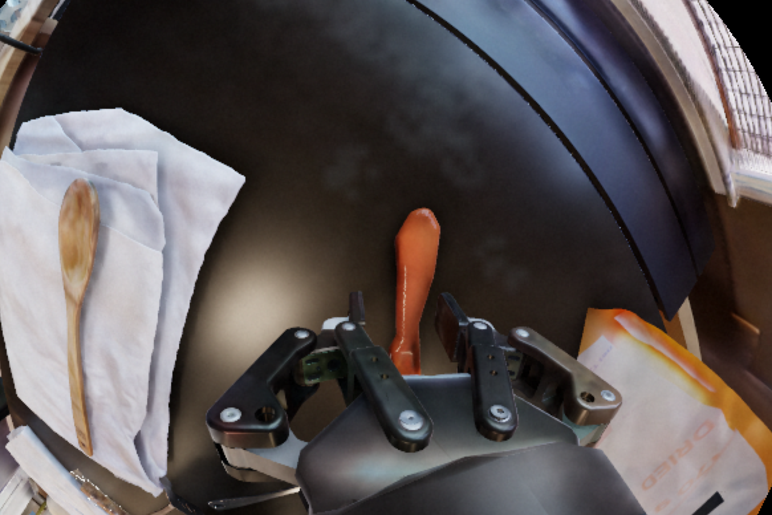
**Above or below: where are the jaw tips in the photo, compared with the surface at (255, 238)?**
below

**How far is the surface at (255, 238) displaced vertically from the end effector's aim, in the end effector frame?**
up: 3.7 centimeters

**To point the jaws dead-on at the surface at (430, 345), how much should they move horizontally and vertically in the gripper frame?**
right: 2.4 centimeters, down: 3.3 centimeters

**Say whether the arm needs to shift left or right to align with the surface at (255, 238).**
left

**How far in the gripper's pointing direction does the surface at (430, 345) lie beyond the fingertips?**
0.9 centimeters

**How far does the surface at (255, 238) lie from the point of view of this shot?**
17.0 centimeters

